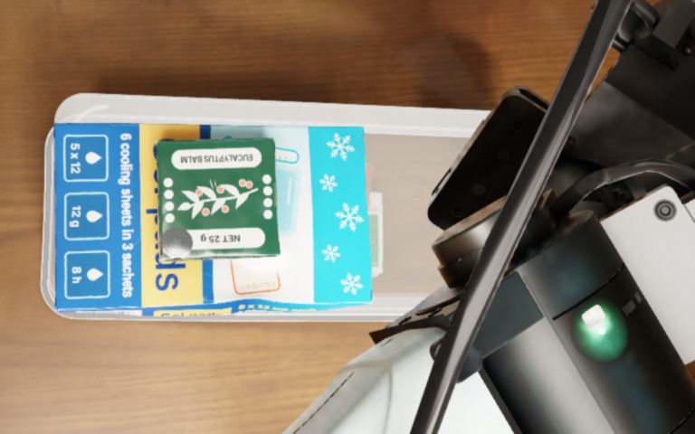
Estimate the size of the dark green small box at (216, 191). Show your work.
True size ≈ 6.2 cm
Opposite edges: (214, 139), (219, 259)
Size in the image = √((219 - 214)² + (259 - 139)²) = 120 px
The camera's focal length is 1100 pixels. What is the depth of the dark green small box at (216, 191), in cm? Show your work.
Depth = focal length × true size / size in the image = 1100 × 6.2 / 120 = 56.8 cm
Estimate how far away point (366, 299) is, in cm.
60.7
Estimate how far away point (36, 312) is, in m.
0.692
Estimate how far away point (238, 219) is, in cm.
57.0
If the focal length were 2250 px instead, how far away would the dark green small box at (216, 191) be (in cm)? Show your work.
Depth = focal length × true size / size in the image = 2250 × 6.2 / 120 = 116.2 cm
